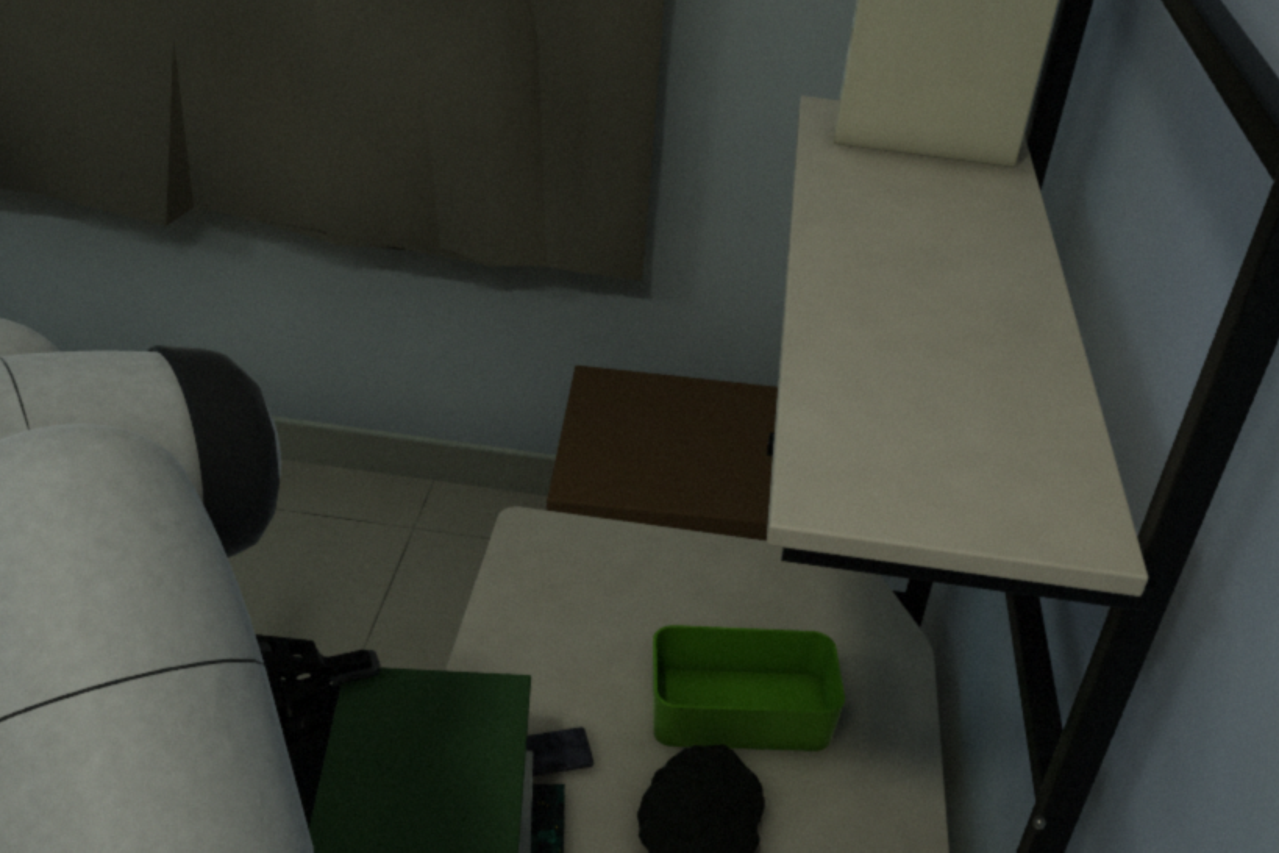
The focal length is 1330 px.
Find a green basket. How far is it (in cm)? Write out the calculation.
Location: (750, 672)
Edge pixels: (652, 684), (842, 691)
Size in the image = sqrt((842 - 652)^2 + (691 - 684)^2) = 190 px
Actual size ≈ 17.8 cm
Depth = focal length * actual size / size in the image = 1330 * 17.8 / 190 = 124.6 cm
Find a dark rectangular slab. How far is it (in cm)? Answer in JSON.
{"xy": [559, 753], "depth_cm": 115.2}
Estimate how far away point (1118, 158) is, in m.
1.000
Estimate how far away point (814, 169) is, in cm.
100.7
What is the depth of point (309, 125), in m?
2.072
